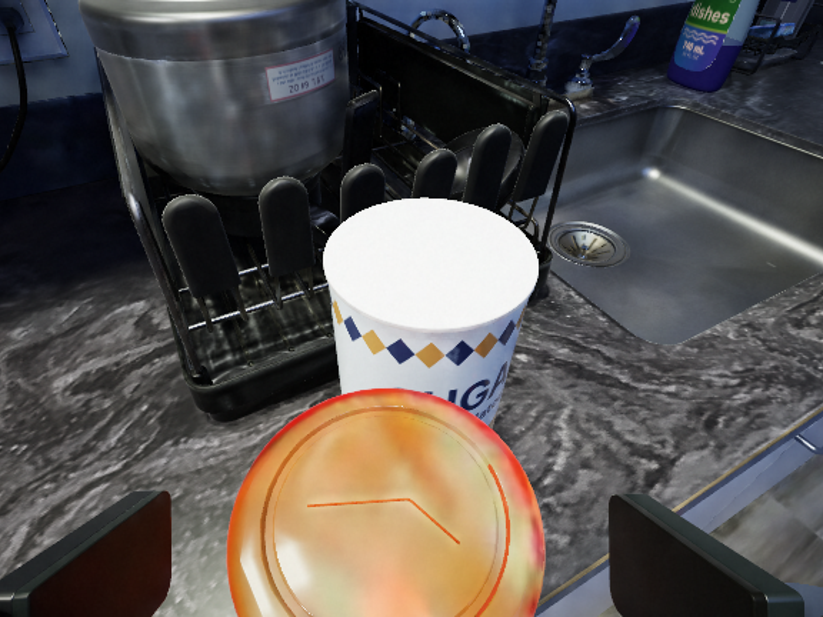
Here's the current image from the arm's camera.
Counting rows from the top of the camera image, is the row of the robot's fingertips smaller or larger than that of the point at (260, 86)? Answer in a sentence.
The row number is larger for the robot's fingertips.

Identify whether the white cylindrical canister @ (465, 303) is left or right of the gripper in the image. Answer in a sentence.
To reach the white cylindrical canister @ (465, 303), the hand has to go right.

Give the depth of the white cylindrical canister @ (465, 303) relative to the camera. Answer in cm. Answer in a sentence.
The distance between the lens and the white cylindrical canister @ (465, 303) is 14.4 centimetres.

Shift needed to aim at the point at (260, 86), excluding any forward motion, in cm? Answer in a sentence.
For a straight-on approach to the point at (260, 86), shift the end effector 7.3 centimetres left and 18.0 centimetres up.

